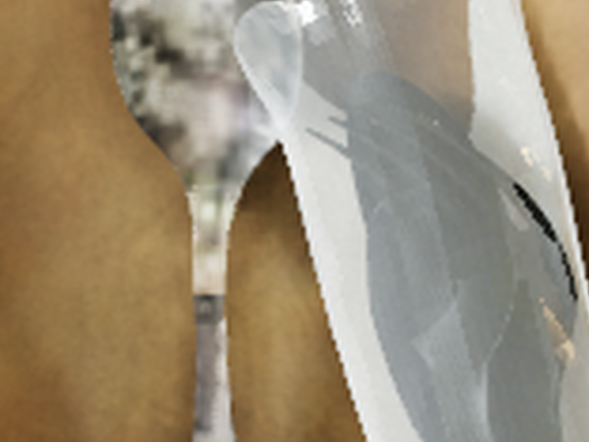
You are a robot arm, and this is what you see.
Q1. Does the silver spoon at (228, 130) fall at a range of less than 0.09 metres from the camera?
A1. nope

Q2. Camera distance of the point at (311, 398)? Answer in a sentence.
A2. From the lens, the point at (311, 398) is about 0.172 metres away.

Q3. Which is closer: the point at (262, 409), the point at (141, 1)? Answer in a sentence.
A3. Between the point at (141, 1) and the point at (262, 409), the nearer to the camera turns out to be the point at (141, 1).

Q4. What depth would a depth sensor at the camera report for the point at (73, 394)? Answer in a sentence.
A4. From the lens, the point at (73, 394) is about 0.167 metres away.

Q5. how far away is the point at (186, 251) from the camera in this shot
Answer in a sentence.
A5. The range from the camera to the point at (186, 251) is 0.163 metres.

